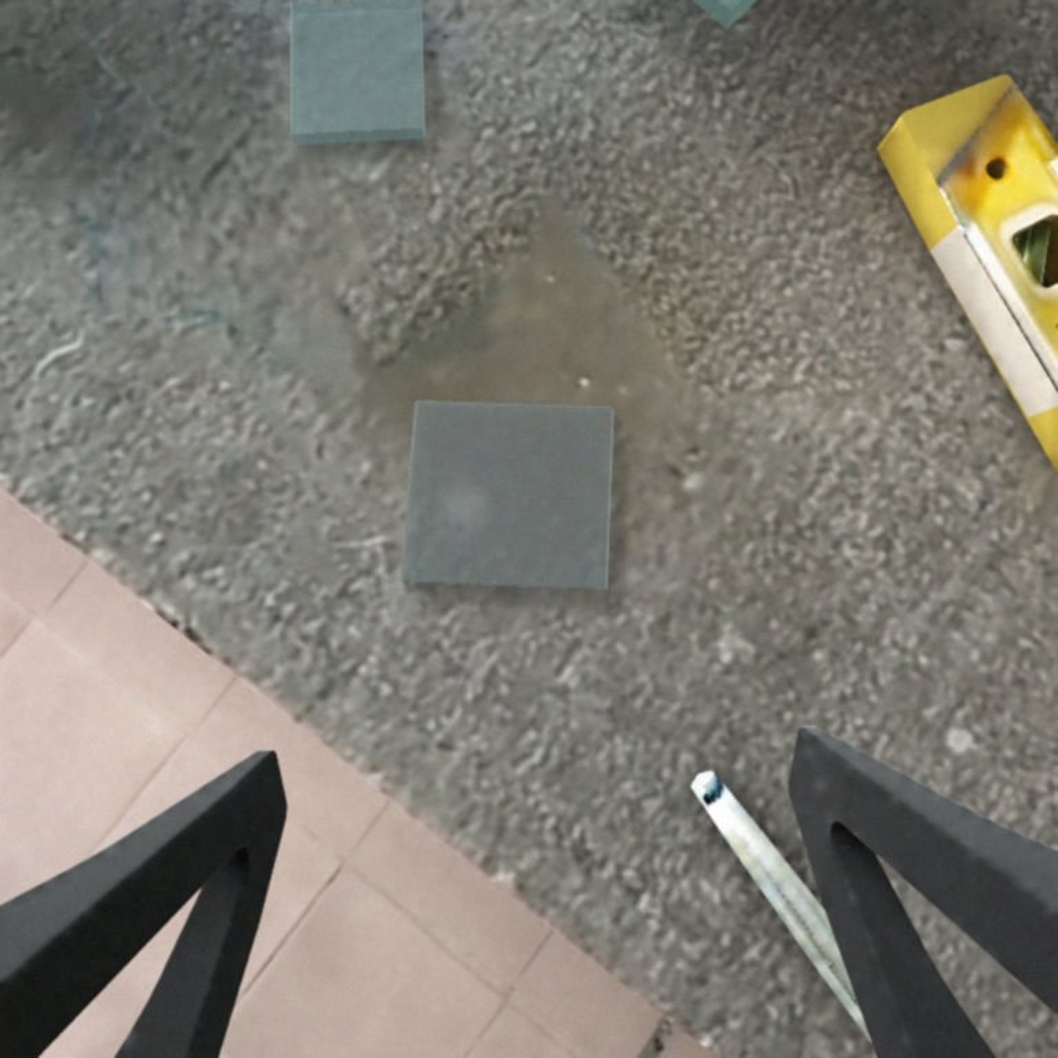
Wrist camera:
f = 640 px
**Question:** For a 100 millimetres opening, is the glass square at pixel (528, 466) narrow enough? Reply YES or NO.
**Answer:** YES

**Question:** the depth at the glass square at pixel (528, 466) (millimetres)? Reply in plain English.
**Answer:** The glass square at pixel (528, 466) appears at a camera distance of 213 millimetres.

